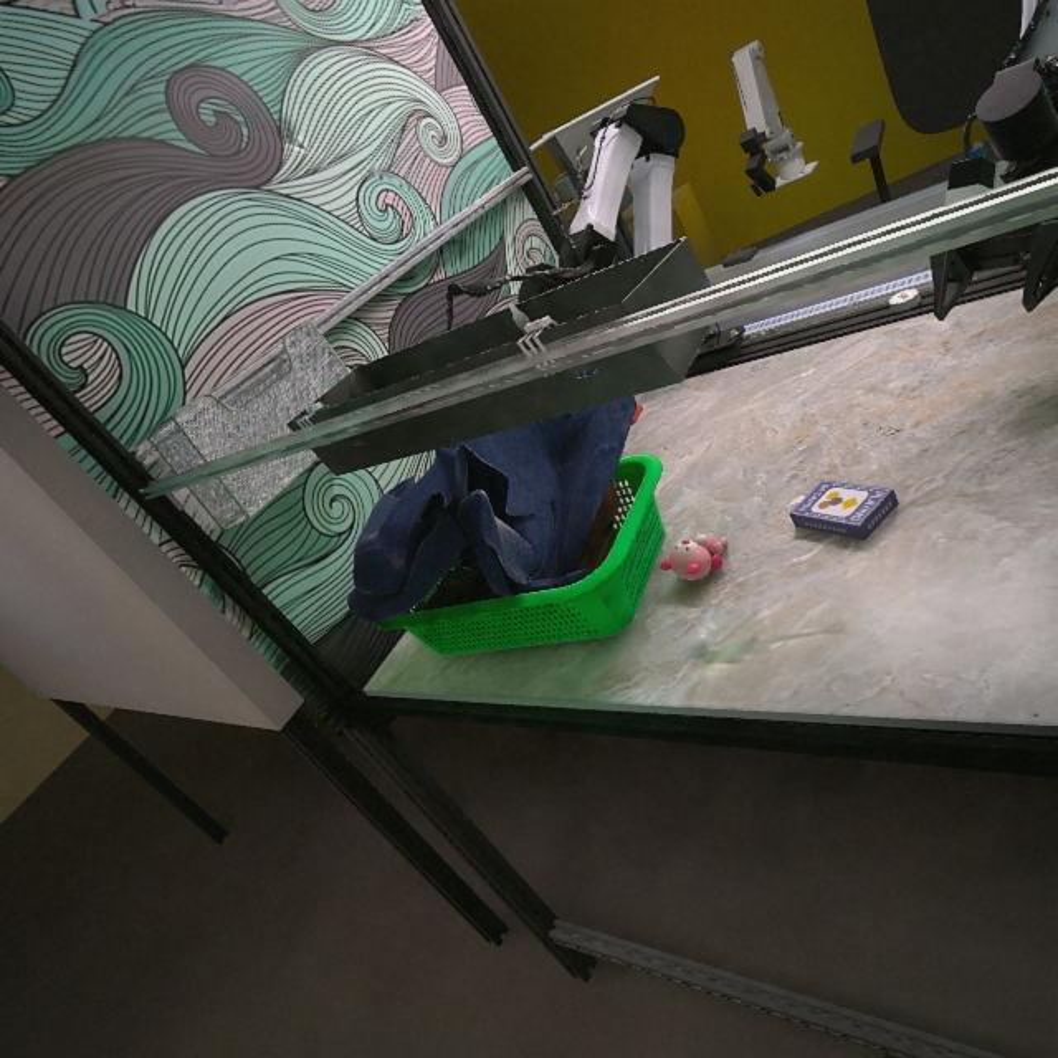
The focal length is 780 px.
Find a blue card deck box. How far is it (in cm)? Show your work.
Location: (842, 518)
Edge pixels: (799, 504), (887, 515)
Size in pixels = √((887 − 799)² + (515 − 504)²) = 89 px
True size ≈ 9.2 cm
Distance = focal length × true size / size in pixels = 780 × 9.2 / 89 = 80.6 cm
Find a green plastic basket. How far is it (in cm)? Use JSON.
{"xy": [612, 594], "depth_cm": 84.7}
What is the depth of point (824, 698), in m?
0.66
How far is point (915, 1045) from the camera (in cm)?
96.6
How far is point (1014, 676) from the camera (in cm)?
58.8
